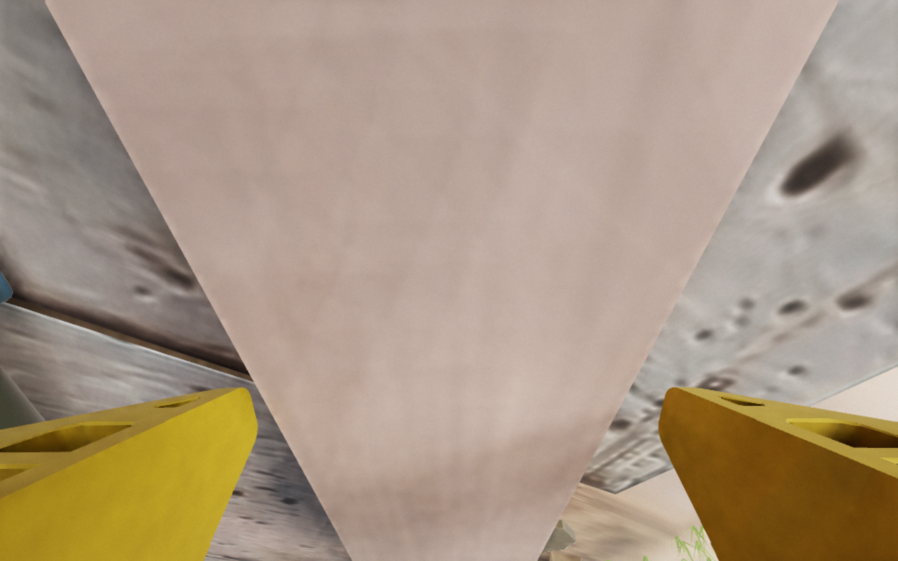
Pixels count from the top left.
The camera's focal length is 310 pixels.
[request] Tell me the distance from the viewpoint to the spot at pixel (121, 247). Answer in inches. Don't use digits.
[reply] three inches
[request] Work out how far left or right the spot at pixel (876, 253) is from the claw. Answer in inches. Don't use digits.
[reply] four inches right
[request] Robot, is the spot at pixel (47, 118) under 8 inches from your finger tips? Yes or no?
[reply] yes
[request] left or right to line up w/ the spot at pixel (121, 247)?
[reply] left
